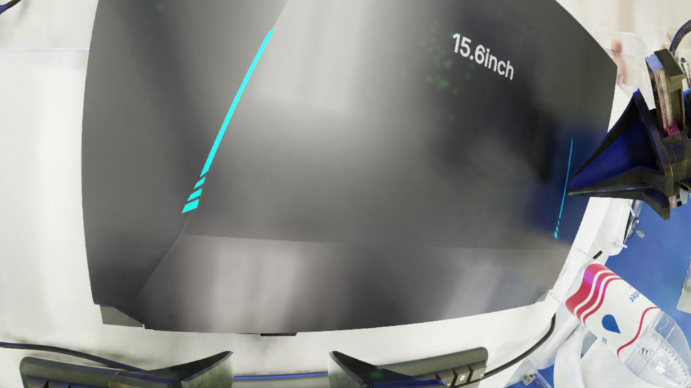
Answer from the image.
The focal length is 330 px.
Robot, how far forward along the gripper's axis is the clear water bottle near (606, 308) from your fingertips?
The remaining forward travel before the fingers are even with the clear water bottle near (606, 308) is 1.6 inches.

by how far is the spot at pixel (116, 371) above or below the gripper axis in the wrist cam image
In the gripper frame, the vertical correction needed to align with the spot at pixel (116, 371) is 1.5 inches down.

From the fingertips, how would one move along the gripper's axes to arrive at the spot at pixel (533, 230)?
Seen from the gripper's frame, the fingertips reach the spot at pixel (533, 230) by moving 6.9 inches to the right, 2.5 inches up and 1.4 inches forward.

Find the distance between the spot at pixel (116, 371) and the camera.
From the lens, the spot at pixel (116, 371) is about 7.7 inches away.

